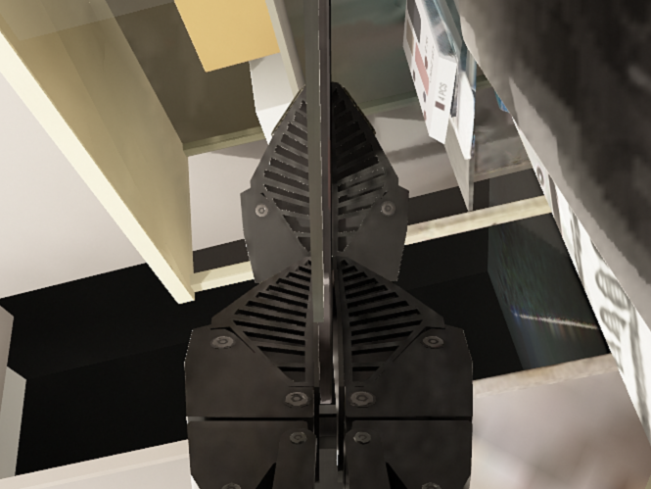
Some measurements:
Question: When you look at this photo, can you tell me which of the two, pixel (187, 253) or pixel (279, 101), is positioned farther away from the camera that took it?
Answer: pixel (187, 253)

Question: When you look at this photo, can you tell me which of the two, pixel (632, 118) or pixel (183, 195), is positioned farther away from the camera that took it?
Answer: pixel (183, 195)

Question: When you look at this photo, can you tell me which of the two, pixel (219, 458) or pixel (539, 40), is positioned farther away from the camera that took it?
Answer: pixel (539, 40)

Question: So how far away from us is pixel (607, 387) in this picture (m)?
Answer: 1.69 m

